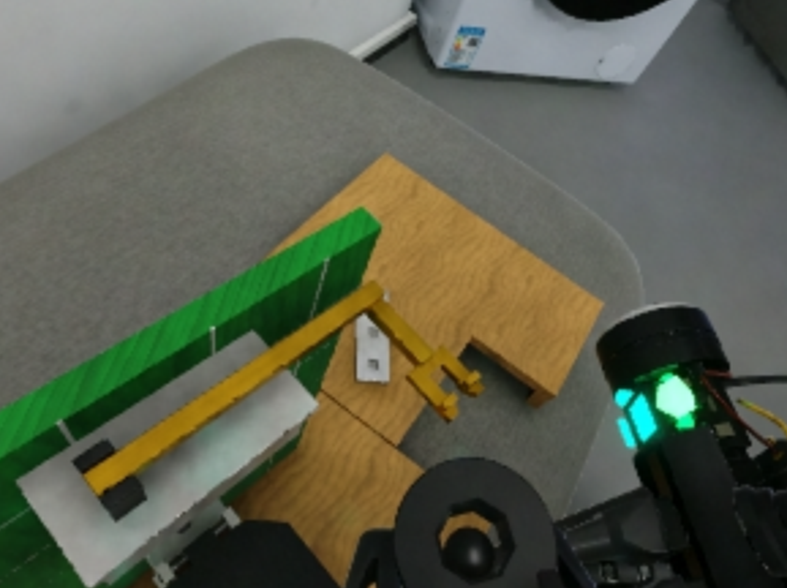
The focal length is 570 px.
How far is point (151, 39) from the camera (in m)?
0.669
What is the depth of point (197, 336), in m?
0.144
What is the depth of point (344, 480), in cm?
36.4
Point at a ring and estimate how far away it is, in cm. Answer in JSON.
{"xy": [456, 494], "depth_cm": 8.6}
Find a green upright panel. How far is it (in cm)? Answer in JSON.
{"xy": [254, 352], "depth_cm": 16.1}
